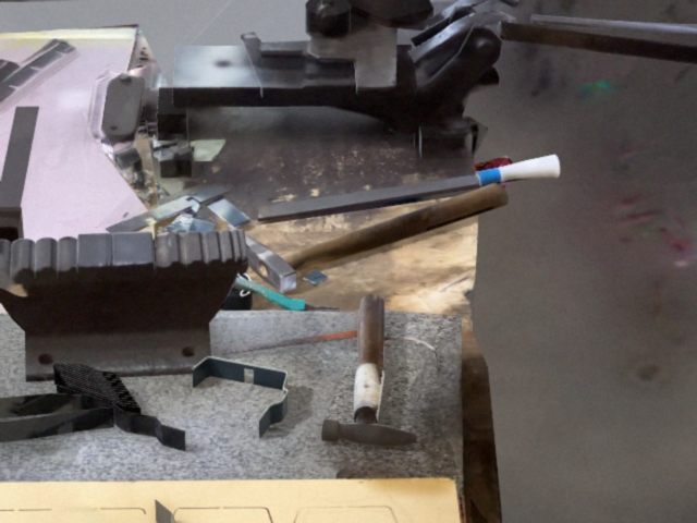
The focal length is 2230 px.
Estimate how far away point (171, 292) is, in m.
2.260
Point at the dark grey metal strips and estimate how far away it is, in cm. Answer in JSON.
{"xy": [22, 78], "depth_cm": 287.4}
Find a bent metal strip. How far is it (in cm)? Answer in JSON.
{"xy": [206, 371], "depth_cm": 224.9}
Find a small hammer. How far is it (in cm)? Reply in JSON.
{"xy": [384, 435], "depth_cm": 214.1}
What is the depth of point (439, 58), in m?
2.748
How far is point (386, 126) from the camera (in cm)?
276.1
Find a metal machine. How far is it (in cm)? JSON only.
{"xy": [340, 88], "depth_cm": 269.2}
